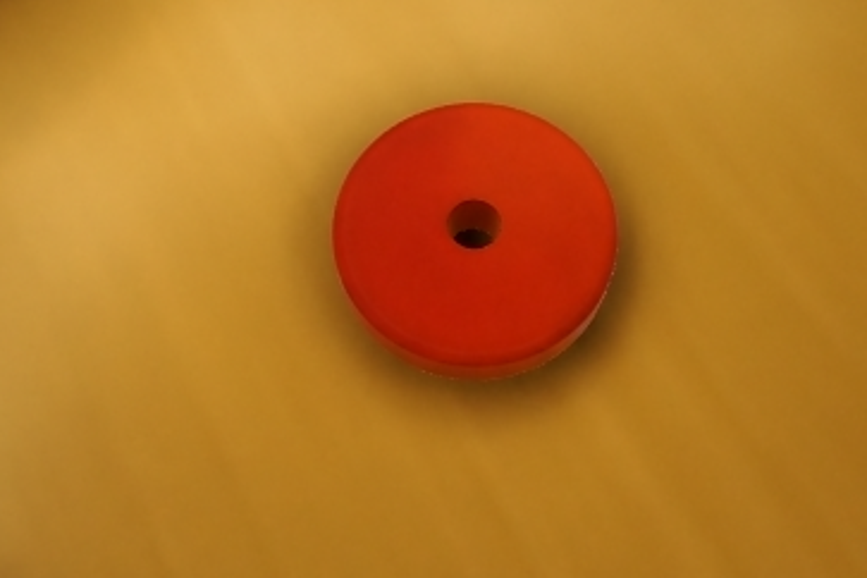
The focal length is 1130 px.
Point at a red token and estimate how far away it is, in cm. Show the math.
Location: (476, 177)
Endpoints: (332, 241), (618, 241)
Span in the image = 618 - 332 = 286 px
True span ≈ 3.6 cm
Depth = focal length · true span / span in the image = 1130 · 3.6 / 286 = 14.2 cm
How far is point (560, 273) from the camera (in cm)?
14.2
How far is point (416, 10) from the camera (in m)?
0.169
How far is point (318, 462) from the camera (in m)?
0.145
